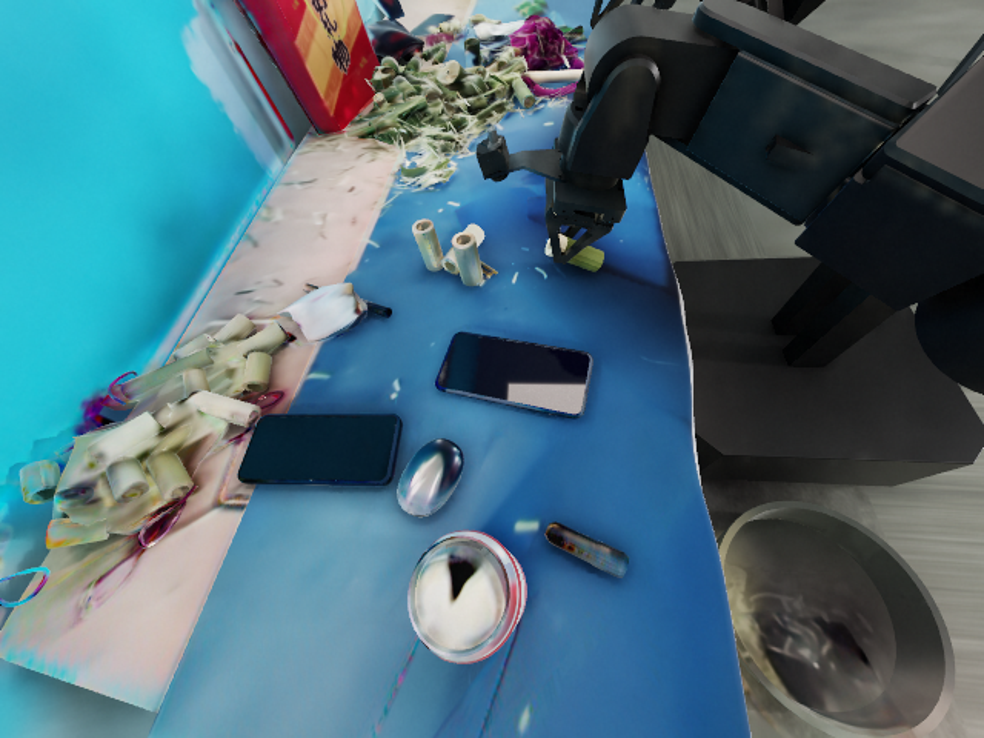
The estimated distance from the glossy oval gadget @ (x=440, y=455) to the upright off-white tube @ (x=426, y=237) is 26 centimeters.
Along its longest axis, the glossy oval gadget @ (x=440, y=455) measures 7 centimeters.
In the comparison between the upright off-white tube @ (x=426, y=237) and the black smartphone @ (x=349, y=438), the closer to the camera is the black smartphone.
The camera is separated from the glossy oval gadget @ (x=440, y=455) by 33 centimeters.
To fit around the glossy oval gadget @ (x=440, y=455), the fingers should spread 5 centimeters.
